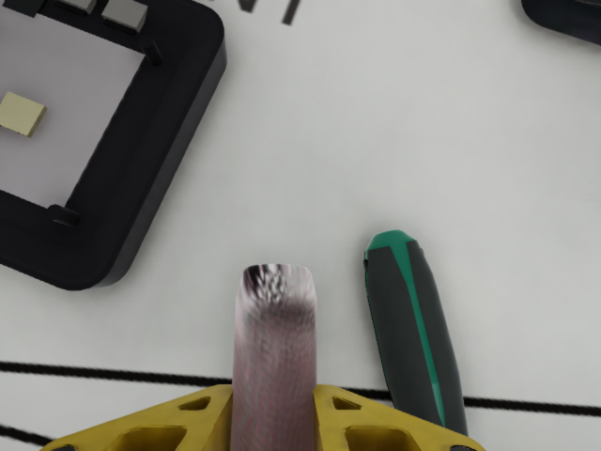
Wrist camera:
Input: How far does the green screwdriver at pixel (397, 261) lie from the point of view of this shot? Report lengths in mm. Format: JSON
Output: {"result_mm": 120}
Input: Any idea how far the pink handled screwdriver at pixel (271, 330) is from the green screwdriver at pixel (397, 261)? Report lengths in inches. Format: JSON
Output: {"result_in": 2.2}
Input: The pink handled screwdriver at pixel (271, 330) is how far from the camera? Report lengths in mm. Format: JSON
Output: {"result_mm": 79}
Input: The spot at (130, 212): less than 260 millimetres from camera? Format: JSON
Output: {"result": true}
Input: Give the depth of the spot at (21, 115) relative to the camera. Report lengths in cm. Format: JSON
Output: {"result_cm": 13.0}
